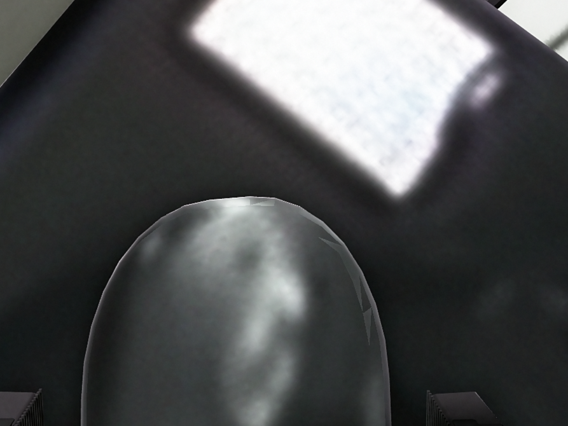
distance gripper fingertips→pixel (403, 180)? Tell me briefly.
Straight-line range from the fingertips to pixel (403, 180): 65mm.
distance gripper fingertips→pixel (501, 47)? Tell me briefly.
Straight-line range from the fingertips to pixel (501, 47): 103mm.
